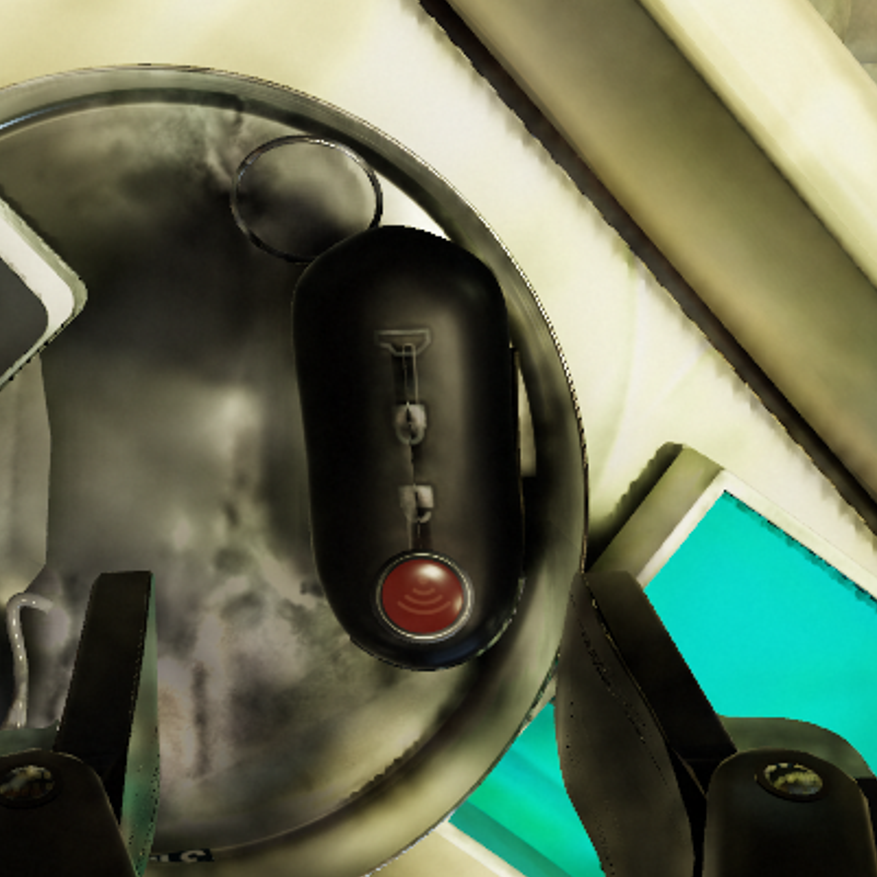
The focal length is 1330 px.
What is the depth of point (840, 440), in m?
0.201
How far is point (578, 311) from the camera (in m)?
0.211
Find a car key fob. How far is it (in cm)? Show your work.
Pixel: (396, 499)
Endpoints: (301, 417), (518, 367)
Size in pixels = sqrt((518 - 301)^2 + (417 - 367)^2) = 223 px
Physical size ≈ 3.2 cm
Distance from the camera = focal length * physical size / size in pixels = 1330 * 3.2 / 223 = 19.1 cm
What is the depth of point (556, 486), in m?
0.211
